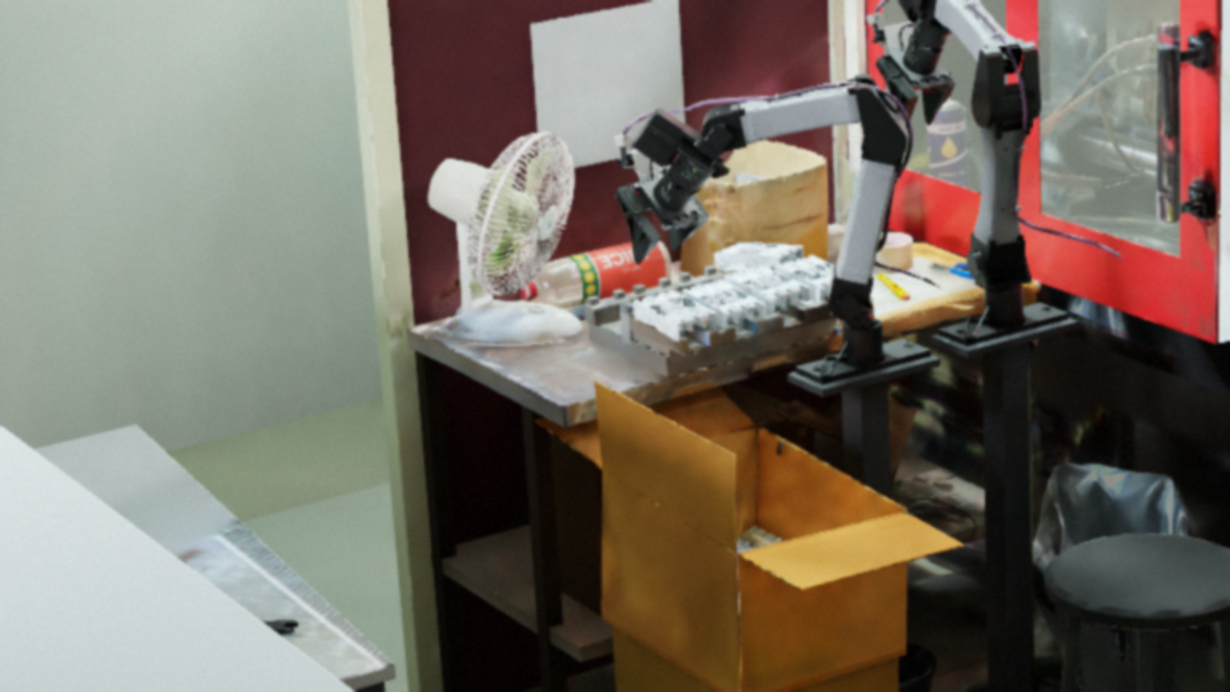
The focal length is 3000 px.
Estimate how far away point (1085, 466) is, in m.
5.47
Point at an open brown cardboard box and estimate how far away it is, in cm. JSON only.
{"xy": [697, 514], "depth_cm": 442.4}
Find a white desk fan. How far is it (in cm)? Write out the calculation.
Pixel: (487, 207)
Edges: (498, 157), (513, 342)
Apparent span = √((513 − 498)² + (342 − 157)²) = 186 px
Real span ≈ 30.8 cm
Depth = focal length × real span ÷ apparent span = 3000 × 30.8 ÷ 186 = 496.8 cm
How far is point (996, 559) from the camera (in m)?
4.95
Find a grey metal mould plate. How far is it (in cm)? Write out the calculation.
Pixel: (723, 345)
Edges: (589, 338), (827, 335)
Apparent span = √((827 − 589)² + (338 − 335)²) = 238 px
Real span ≈ 39.2 cm
Depth = focal length × real span ÷ apparent span = 3000 × 39.2 ÷ 238 = 494.1 cm
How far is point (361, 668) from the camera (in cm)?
408.5
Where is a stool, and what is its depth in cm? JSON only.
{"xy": [1105, 572], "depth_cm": 457.5}
